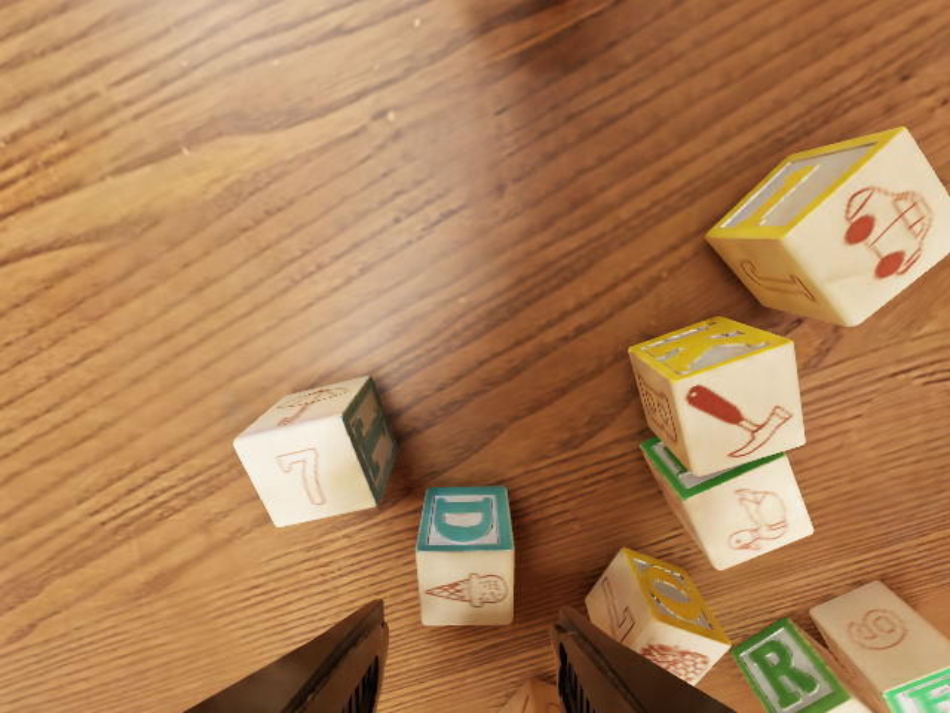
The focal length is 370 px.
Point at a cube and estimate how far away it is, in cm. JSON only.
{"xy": [460, 523], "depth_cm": 11.8}
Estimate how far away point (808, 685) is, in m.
0.138
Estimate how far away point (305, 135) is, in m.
0.100
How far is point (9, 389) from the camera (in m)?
0.123
